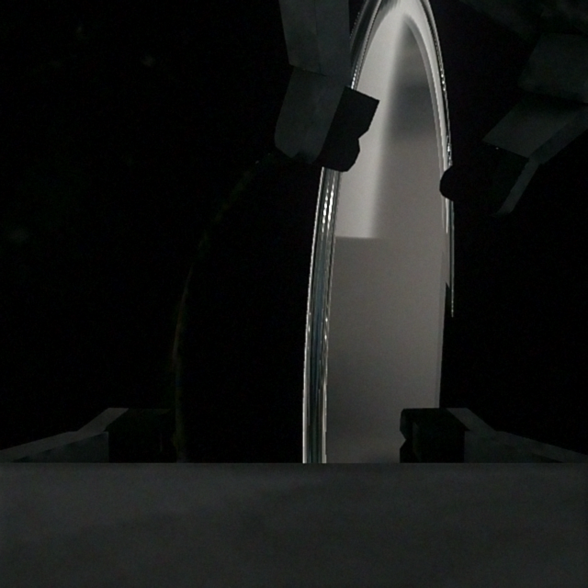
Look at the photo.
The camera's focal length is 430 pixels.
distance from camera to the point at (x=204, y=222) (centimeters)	19
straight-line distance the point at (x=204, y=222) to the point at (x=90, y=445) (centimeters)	12
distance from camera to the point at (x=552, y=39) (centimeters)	12
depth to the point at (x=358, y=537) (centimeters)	4
